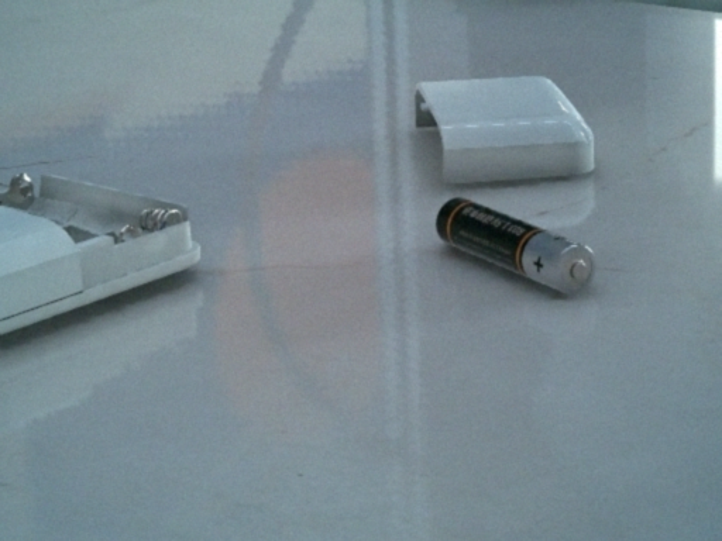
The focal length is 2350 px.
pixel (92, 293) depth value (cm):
45.9
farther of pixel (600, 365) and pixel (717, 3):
pixel (717, 3)
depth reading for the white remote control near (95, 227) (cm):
49.6
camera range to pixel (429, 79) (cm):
64.0
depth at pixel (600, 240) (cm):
49.4
